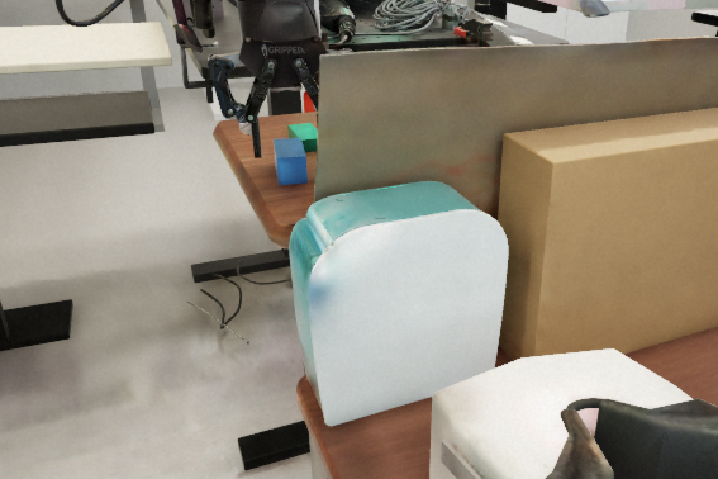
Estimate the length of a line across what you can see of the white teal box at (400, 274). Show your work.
Physical span ≈ 19.1 cm
Endpoints: (386, 186), (421, 399)
Span in the image = √((421 − 386)² + (399 − 186)²) = 216 px
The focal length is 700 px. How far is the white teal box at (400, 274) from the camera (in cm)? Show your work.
Distance from the camera = focal length × physical span / span in the image = 700 × 19.1 / 216 = 61.9 cm
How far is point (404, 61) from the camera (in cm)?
54.5
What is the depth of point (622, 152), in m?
0.587
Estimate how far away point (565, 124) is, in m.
0.655
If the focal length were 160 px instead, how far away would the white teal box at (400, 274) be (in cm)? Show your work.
Distance from the camera = focal length × physical span / span in the image = 160 × 19.1 / 216 = 14.1 cm
